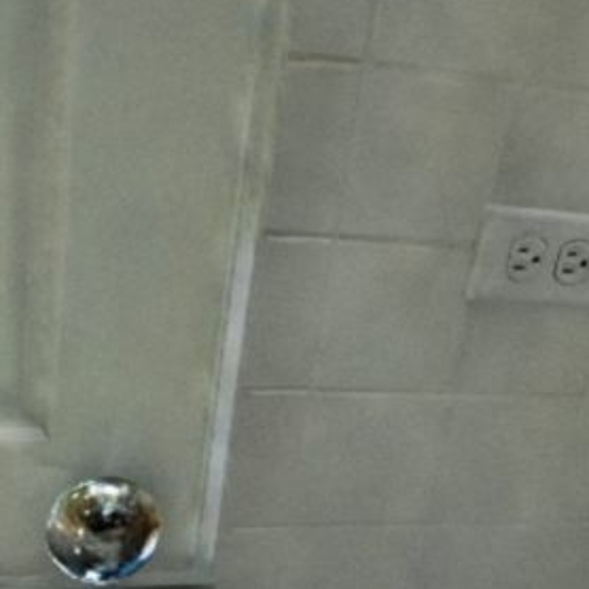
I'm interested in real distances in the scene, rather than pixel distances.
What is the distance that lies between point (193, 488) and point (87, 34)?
0.450 ft

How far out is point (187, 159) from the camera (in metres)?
0.244

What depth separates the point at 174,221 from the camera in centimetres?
24.9

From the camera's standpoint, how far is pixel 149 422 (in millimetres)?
267

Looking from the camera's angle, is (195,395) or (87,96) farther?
(195,395)

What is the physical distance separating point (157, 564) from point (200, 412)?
55 millimetres

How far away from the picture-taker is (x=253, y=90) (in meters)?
0.244

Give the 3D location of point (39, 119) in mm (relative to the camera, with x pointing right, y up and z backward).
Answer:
(-67, 46, -236)

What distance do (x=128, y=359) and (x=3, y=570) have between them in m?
0.079

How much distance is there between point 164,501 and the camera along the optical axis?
0.277m

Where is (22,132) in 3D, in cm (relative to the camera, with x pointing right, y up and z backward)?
(-7.2, 4.3, -23.6)

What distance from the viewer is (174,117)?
23.9 cm

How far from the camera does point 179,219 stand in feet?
0.816

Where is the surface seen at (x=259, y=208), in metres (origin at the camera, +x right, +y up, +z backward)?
(-0.010, 0.024, -0.259)

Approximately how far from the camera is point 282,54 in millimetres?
247

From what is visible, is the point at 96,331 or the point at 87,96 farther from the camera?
the point at 96,331

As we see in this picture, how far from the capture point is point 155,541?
0.838 ft

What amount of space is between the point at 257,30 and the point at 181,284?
71mm

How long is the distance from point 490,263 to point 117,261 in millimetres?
435

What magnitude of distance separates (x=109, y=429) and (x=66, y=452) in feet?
0.047
